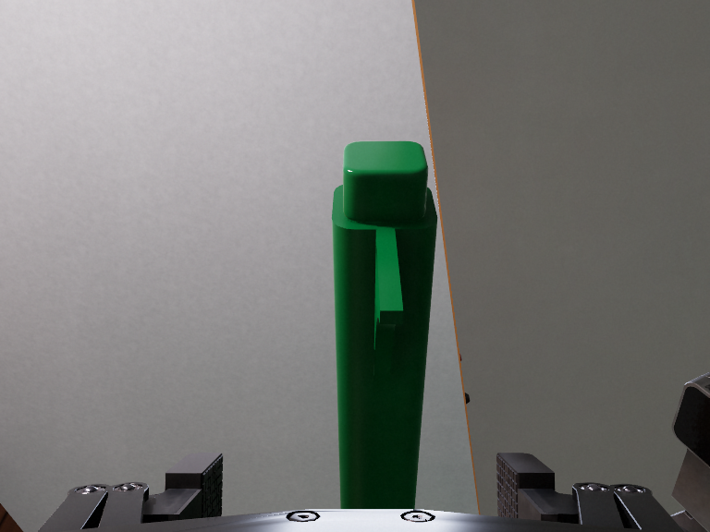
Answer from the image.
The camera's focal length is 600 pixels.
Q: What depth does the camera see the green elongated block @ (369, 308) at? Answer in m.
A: The depth is 0.138 meters.
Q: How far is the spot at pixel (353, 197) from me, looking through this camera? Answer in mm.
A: 126 millimeters, roughly.
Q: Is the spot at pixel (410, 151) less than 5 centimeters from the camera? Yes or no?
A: no
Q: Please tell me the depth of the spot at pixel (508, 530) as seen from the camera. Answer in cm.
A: 7.8 centimeters.
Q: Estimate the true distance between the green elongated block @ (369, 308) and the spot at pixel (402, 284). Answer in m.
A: Best guess: 0.010 meters.
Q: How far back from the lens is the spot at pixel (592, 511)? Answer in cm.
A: The depth is 9.7 centimeters.
